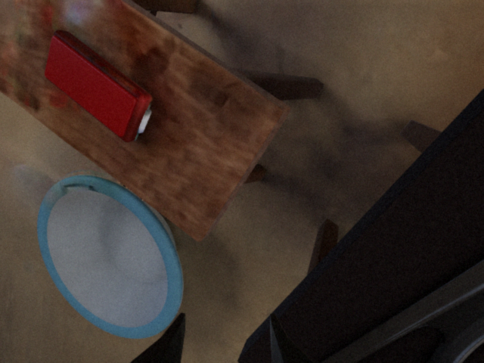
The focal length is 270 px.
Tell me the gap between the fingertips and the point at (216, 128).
0.166 meters
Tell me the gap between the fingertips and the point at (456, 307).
0.149 meters
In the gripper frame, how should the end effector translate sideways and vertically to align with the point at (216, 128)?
left 0.015 meters, up 0.145 meters
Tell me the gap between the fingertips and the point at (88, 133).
0.264 meters
